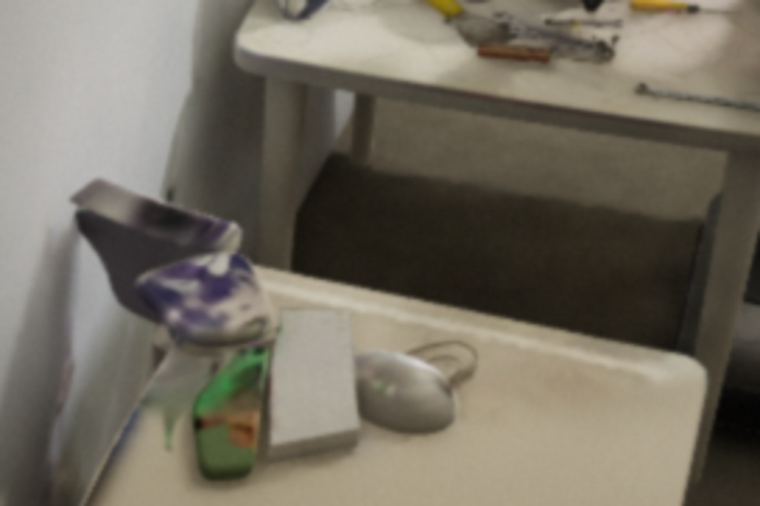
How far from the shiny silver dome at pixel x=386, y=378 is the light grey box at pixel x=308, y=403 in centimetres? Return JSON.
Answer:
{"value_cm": 10}
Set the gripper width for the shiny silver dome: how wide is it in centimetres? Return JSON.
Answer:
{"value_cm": 11}
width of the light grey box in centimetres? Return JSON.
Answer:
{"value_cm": 10}
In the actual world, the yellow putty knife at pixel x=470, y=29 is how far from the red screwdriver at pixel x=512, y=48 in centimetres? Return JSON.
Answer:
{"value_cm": 10}
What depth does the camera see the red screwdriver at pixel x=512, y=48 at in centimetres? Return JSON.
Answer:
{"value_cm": 265}
